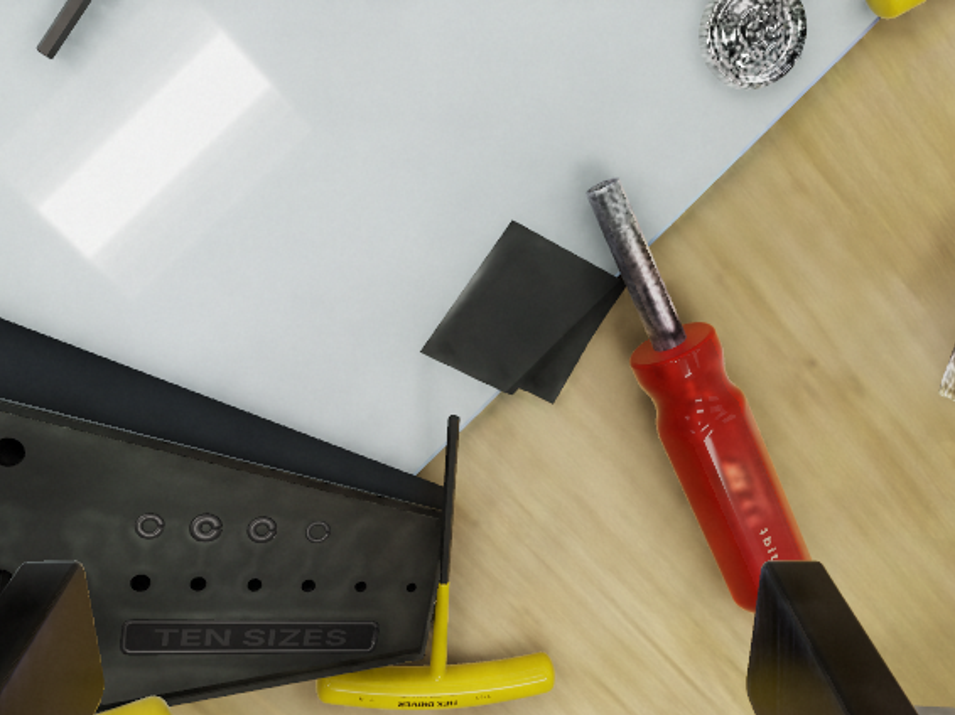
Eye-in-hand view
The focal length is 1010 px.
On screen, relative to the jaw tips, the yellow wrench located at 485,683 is lower.
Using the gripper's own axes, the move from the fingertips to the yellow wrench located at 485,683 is 13 millimeters right, 142 millimeters down and 151 millimeters forward.
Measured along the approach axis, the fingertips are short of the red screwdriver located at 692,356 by 158 millimeters.
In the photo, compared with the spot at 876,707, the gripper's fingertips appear higher.
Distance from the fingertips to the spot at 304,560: 170 millimeters.
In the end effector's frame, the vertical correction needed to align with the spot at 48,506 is 57 millimeters down.
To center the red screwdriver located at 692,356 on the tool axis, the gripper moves 74 millimeters right and 27 millimeters down.
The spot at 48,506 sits 173 millimeters from the gripper's fingertips.
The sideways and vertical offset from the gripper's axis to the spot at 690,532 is 84 millimeters right and 100 millimeters down.
